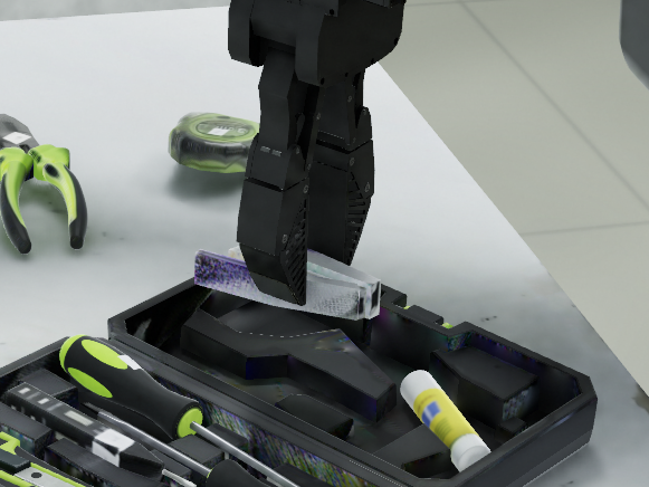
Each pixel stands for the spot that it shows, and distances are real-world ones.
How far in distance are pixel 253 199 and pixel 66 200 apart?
12.50 inches

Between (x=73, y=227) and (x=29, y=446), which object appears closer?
(x=29, y=446)

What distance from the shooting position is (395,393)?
1.352 m

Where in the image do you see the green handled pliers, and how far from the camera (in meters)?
(54,162), 1.568 meters

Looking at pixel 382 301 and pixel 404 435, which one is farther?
pixel 382 301

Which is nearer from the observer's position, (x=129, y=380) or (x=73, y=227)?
(x=129, y=380)

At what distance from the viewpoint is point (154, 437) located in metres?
1.287

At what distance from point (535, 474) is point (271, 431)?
0.469 ft

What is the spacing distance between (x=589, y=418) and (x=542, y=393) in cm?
4.1

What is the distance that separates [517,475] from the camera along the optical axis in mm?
1279

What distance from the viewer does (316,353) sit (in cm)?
137.4

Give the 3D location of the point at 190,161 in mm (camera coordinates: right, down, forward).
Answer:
(-86, -53, 1584)

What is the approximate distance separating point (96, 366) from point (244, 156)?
30.3 cm

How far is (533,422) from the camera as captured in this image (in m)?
1.345

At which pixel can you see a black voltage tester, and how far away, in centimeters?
[77, 420], 127.7 centimeters

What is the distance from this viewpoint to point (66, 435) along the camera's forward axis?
127.6 centimetres

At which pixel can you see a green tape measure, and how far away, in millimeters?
[215,132], 1593 millimeters

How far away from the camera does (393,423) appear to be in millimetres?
1338

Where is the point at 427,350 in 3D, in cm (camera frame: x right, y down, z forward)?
(5.8, 6.0, 138.0)

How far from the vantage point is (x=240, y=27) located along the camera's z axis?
1.223 m
